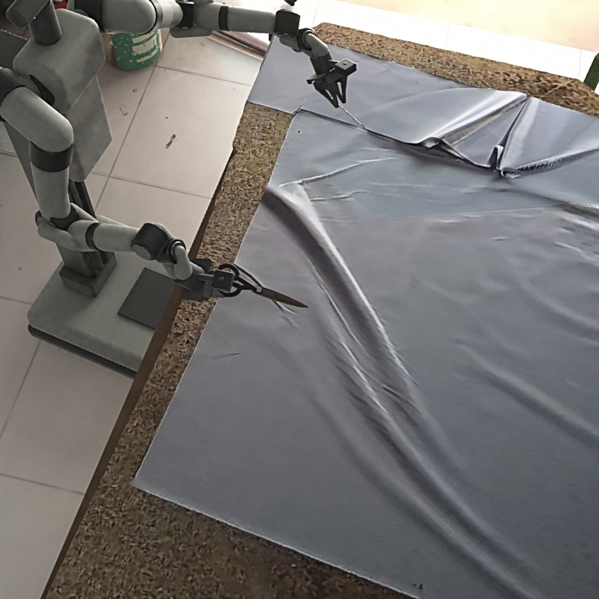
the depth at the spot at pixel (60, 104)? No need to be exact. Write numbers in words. one hundred sixty-eight centimetres
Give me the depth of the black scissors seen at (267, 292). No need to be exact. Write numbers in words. one hundred eighty-five centimetres
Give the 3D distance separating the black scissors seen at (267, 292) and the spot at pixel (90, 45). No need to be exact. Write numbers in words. sixty-seven centimetres
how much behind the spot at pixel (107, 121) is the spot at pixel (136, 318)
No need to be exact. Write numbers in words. sixty-four centimetres
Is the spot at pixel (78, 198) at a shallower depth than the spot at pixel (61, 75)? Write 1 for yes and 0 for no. 0
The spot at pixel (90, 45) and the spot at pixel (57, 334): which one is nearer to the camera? the spot at pixel (90, 45)
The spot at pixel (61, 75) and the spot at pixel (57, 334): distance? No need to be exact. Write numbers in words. one hundred seventeen centimetres
